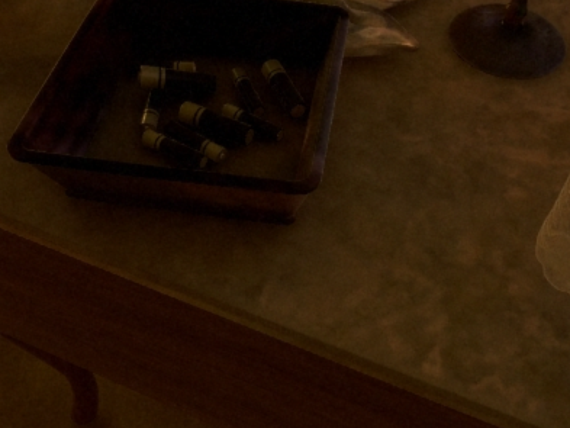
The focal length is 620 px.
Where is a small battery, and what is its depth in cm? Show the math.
Location: (266, 128)
Edges: (222, 108), (282, 136)
Span in the image = sqrt((282 - 222)^2 + (136 - 108)^2) = 66 px
True span ≈ 4.5 cm
Distance = focal length * true span / span in the image = 620 * 4.5 / 66 = 42.3 cm
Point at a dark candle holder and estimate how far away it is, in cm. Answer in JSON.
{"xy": [499, 48], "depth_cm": 47.3}
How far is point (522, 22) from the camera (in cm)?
48.9
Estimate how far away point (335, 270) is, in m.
0.354
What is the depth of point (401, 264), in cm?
35.9
